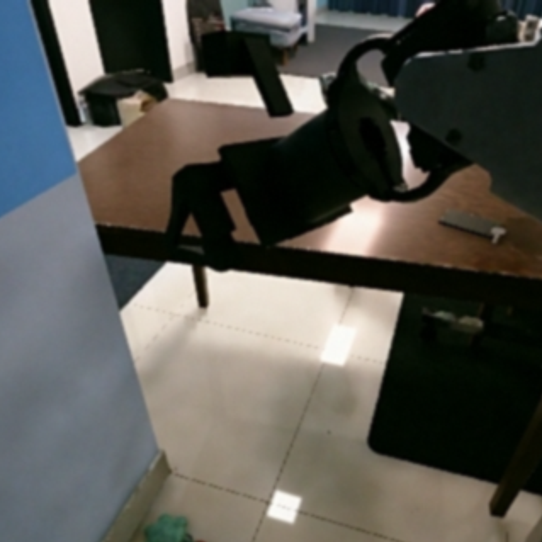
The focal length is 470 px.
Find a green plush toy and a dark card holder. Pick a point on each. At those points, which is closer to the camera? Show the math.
Green plush toy: pixel (160, 532), depth: about 111.8 cm
Dark card holder: pixel (449, 218), depth: about 88.1 cm
Comparison: 88.1 < 111.8
Closer: dark card holder
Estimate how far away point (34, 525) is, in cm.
81.0
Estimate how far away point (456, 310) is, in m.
1.882
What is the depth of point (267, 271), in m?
0.846
